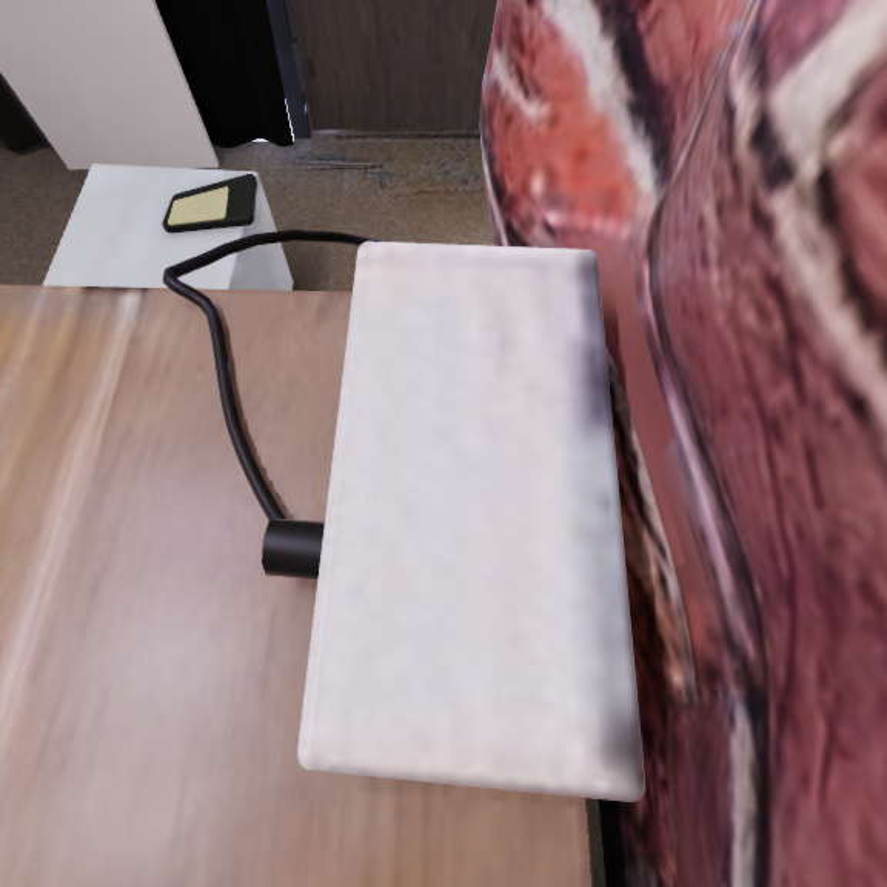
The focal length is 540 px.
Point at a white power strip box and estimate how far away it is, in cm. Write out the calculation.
Position in the image: (485, 561)
Edge pixels: (469, 786), (523, 247)
Size in the image = √((523 - 469)² + (786 - 247)²) = 542 px
Physical size ≈ 13.7 cm
Distance = focal length × physical size / size in the image = 540 × 13.7 / 542 = 13.6 cm
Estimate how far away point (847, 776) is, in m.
0.090
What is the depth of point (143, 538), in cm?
18.0
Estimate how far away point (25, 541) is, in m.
0.182
